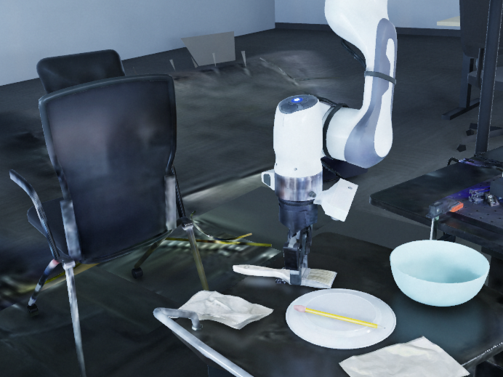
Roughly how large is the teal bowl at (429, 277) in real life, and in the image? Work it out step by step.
True size ~ 16.0 cm
Edges: (392, 273), (487, 273)
Size in pixels = 487 - 392 = 95 px
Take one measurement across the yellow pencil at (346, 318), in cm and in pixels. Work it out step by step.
True size ~ 15.5 cm
Edges: (293, 307), (382, 326)
Size in pixels = sqrt((382 - 293)**2 + (326 - 307)**2) = 91 px
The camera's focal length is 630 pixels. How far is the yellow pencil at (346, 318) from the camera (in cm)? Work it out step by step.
Depth = focal length * true size / size in pixels = 630 * 15.5 / 91 = 107.3 cm
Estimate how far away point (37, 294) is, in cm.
234.0
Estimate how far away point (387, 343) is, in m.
1.029
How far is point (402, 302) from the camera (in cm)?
114.1
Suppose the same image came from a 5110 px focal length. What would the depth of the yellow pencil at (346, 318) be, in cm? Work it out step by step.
Depth = focal length * true size / size in pixels = 5110 * 15.5 / 91 = 870.4 cm
